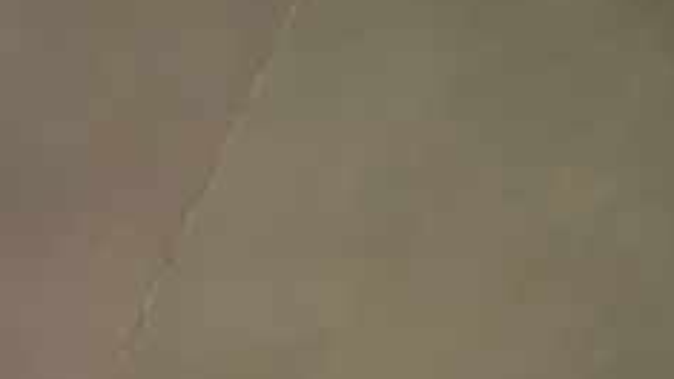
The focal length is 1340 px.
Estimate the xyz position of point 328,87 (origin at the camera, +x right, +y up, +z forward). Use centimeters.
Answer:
(-0.2, 2.4, 31.4)

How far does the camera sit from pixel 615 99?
0.35 meters

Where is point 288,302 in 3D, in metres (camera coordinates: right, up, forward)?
(-0.013, -0.030, 0.348)

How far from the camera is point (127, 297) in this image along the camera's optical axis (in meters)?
0.33

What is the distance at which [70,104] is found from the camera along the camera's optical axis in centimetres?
29.3

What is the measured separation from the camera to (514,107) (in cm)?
33.7

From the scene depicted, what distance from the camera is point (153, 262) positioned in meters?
0.33

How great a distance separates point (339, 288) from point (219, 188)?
0.05m

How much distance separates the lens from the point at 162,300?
0.33 m

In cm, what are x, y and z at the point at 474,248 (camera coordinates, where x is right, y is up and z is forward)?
(3.6, -1.6, 36.0)

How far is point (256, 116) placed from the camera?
31.2 centimetres

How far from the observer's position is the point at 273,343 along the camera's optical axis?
1.164ft

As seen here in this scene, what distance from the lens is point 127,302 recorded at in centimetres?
33.0
